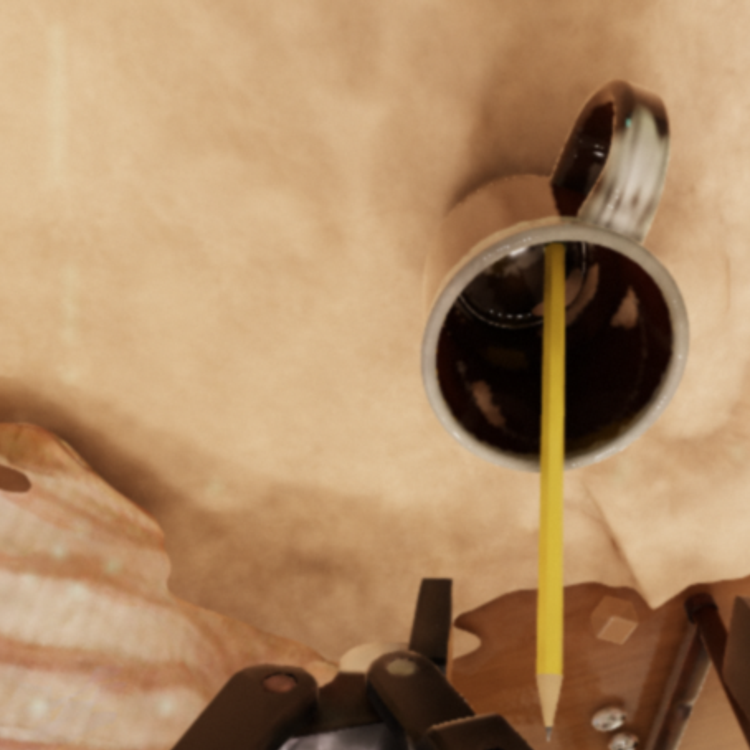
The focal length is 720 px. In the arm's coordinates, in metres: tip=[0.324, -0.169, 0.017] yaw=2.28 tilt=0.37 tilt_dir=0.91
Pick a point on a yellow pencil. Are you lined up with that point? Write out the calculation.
Yellow pencil: pixel (554, 266)
Spot straight below the gripper: (552, 493)
Gap right in the picture ≈ 0.006 m
Gap up in the picture ≈ 0.044 m
Picture right, in the arm's axes = (cos(yaw), sin(yaw)) = (cos(2.28), sin(2.28)) = (-0.651, 0.759)
Picture up, in the arm's axes = (-sin(yaw), cos(yaw)) = (-0.759, -0.651)
Move = gap right · picture right + gap up · picture up = 0.006 · (-0.651, 0.759) + 0.044 · (-0.759, -0.651) = (-0.037, -0.024) m
Goal = tip + move = (0.324, -0.169) + (-0.037, -0.024) = (0.287, -0.193) m
Length of the move = √((-0.037)² + (-0.024)²) = 0.044 m
Lined up (within 0.02 m)? 0.044 ≥ 0.02, so no
